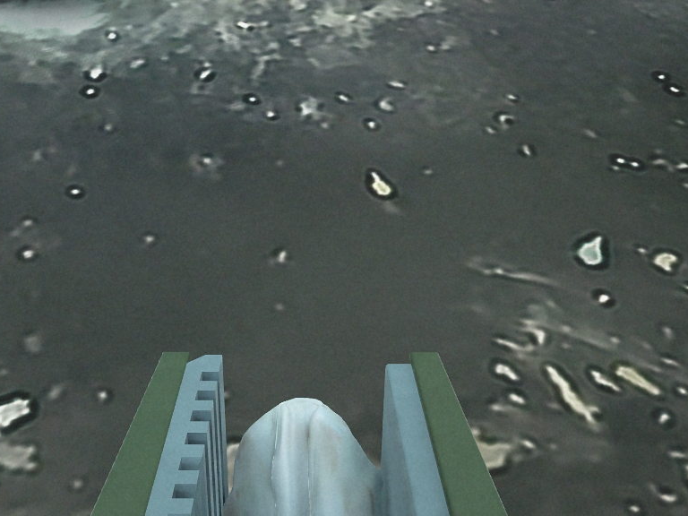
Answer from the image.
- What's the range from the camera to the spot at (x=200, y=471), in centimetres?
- 7.4 centimetres
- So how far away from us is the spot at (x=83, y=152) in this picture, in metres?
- 0.244 metres
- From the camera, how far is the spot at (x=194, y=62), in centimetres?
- 26.8 centimetres
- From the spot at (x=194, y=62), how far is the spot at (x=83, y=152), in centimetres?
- 5.3 centimetres
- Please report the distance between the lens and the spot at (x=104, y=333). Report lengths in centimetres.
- 20.7 centimetres
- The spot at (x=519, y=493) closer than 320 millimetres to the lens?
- yes
